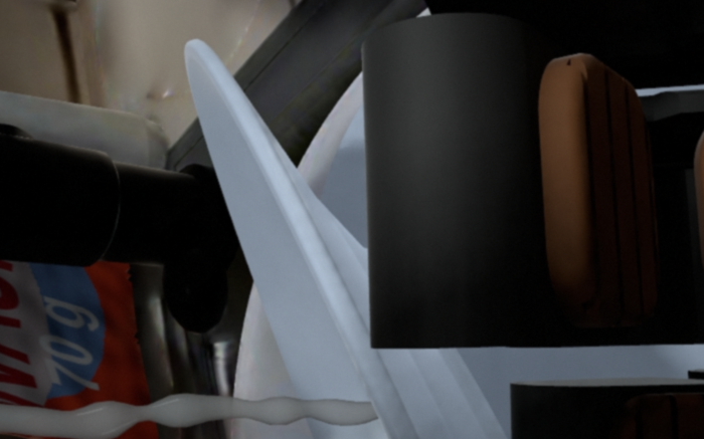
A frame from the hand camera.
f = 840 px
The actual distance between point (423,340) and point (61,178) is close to 10.8 inches.
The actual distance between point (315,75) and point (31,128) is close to 5.1 inches.
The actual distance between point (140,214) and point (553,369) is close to 6.6 inches.
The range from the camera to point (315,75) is 12.5 inches.
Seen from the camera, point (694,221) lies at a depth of 2.6 inches.
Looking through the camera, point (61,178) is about 11.8 inches away.
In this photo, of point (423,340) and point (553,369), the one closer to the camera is point (423,340).
